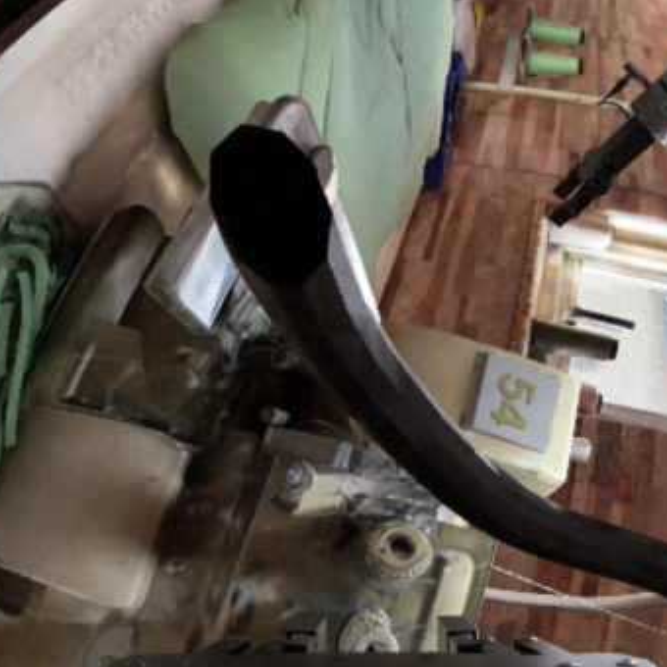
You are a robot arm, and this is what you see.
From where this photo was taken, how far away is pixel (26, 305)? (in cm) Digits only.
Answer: 21.2
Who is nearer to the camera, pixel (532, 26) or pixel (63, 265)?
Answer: pixel (63, 265)
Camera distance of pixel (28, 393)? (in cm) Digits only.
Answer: 21.9
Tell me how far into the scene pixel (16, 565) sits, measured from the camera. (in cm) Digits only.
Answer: 18.4
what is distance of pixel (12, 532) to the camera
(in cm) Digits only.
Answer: 18.9
